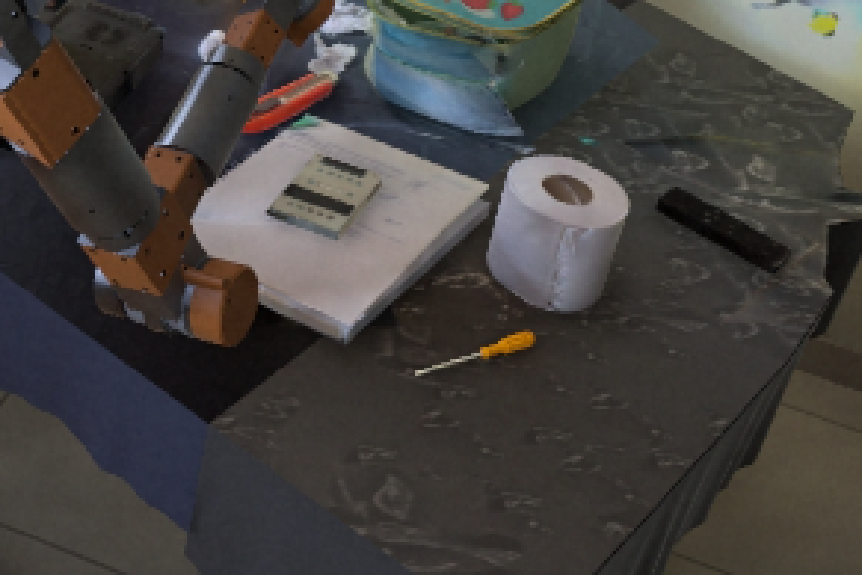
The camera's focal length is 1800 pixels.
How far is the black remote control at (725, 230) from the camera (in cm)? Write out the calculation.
Real size ≈ 13.9 cm
Edges: (661, 195), (785, 263)
Size in the image = √((785 − 661)² + (263 − 195)²) = 141 px
Depth = focal length × real size ÷ size in the image = 1800 × 13.9 ÷ 141 = 177.4 cm
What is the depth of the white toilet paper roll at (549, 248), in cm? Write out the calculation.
Real size ≈ 14.6 cm
Edges: (531, 305), (578, 160)
Size in the image = √((578 − 531)² + (305 − 160)²) = 152 px
Depth = focal length × real size ÷ size in the image = 1800 × 14.6 ÷ 152 = 172.9 cm
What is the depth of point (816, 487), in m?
2.63
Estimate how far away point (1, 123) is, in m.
1.14
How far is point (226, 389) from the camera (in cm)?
154.1
